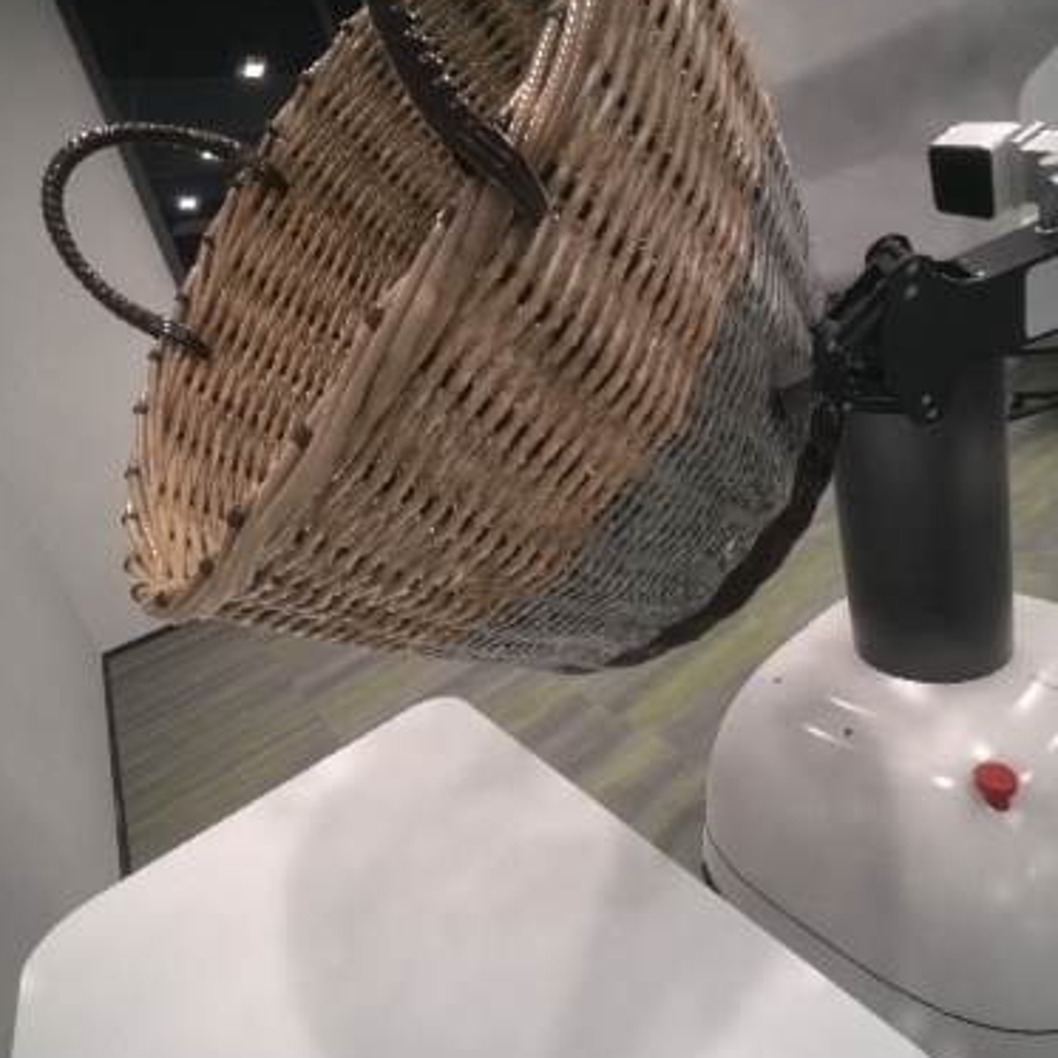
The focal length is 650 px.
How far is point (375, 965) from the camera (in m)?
0.43
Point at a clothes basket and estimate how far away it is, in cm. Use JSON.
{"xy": [588, 435], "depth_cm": 25.0}
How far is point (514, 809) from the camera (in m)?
0.54
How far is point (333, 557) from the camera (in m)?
0.24
